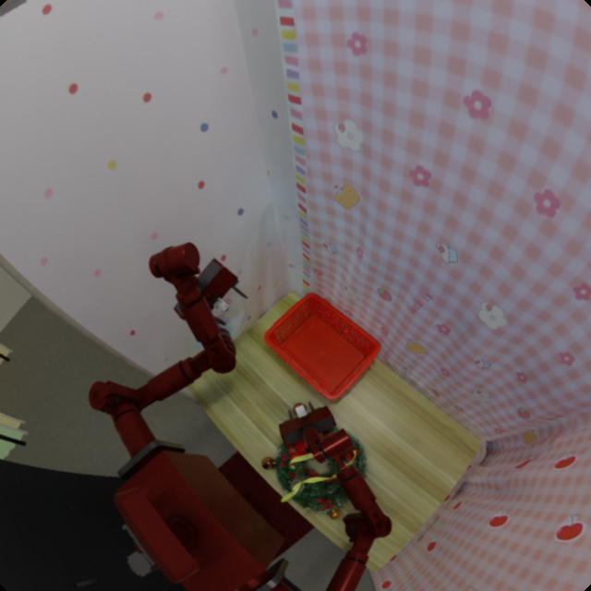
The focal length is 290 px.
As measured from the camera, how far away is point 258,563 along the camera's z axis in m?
0.335

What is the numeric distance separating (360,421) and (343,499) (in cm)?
28.0

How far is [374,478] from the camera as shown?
793 mm

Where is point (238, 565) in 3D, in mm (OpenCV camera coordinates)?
(-100, 475, 334)

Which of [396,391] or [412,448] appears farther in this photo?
[396,391]

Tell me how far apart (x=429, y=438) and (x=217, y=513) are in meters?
0.759

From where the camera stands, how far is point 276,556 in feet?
3.234

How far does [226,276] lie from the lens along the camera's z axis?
2.226ft

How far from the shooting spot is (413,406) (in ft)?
2.989

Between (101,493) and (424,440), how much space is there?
1614mm

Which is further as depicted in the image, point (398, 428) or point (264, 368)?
point (264, 368)

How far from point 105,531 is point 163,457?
1.091 metres

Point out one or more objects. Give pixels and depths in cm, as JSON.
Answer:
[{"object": "red plastic basket", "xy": [310, 358], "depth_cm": 105.9}]

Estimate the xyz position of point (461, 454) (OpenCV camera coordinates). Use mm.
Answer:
(588, 565, 782)

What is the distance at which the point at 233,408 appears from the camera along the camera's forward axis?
0.984 m

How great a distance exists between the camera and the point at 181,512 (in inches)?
15.48

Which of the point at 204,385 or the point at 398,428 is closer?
the point at 398,428

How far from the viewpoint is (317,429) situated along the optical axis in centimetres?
76.7
